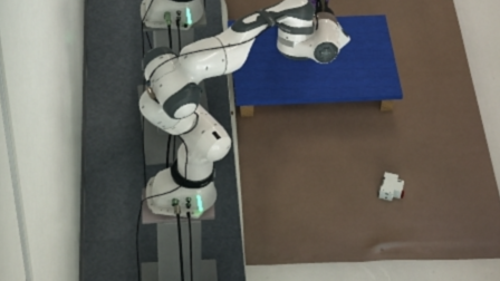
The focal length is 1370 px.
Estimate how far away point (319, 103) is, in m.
4.497
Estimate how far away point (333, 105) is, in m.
4.491
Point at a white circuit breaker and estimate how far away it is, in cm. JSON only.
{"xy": [392, 184], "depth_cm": 422.1}
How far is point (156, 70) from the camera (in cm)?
381.2
